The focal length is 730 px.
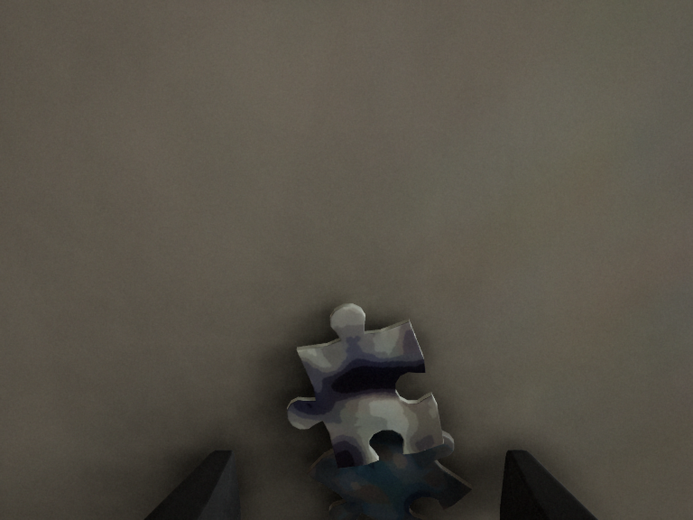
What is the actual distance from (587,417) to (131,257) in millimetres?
68

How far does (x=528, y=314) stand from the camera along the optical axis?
0.319ft

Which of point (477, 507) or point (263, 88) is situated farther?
point (477, 507)

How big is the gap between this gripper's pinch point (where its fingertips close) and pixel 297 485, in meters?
0.01

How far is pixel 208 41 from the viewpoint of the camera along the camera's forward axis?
0.268 feet

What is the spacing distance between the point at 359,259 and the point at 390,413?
0.02 m

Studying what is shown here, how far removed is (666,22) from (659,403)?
2.09 inches

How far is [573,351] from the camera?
0.328ft

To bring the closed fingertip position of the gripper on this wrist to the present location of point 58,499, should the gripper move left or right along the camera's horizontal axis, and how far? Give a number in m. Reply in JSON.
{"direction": "left", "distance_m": 0.049}

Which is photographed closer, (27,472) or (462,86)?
(462,86)

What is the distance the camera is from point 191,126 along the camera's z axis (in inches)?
3.40

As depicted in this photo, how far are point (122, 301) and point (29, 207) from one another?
0.055 feet

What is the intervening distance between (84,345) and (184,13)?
48 mm

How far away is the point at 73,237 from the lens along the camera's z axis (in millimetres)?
94

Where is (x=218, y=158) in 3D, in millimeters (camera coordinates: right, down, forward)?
(-15, -12, 88)

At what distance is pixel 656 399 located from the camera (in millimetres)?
103

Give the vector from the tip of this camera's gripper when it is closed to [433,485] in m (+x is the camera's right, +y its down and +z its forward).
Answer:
(0.010, 0.000, -0.001)

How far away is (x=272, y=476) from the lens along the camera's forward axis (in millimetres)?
113

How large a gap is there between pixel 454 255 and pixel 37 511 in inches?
3.13

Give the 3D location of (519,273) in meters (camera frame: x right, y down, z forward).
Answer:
(0.022, 0.002, 0.094)

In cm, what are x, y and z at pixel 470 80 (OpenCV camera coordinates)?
(1.4, -2.0, 8.3)

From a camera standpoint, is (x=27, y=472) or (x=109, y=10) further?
(x=27, y=472)

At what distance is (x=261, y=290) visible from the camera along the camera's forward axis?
97mm

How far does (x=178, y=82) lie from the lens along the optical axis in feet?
0.28
